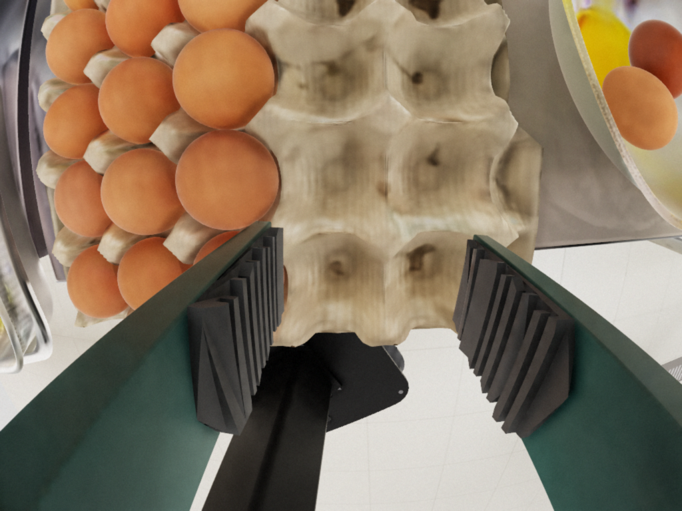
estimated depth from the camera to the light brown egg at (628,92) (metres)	0.11
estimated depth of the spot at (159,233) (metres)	0.16
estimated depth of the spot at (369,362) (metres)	0.75
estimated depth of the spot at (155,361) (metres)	0.03
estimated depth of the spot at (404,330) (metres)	0.15
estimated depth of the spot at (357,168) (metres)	0.16
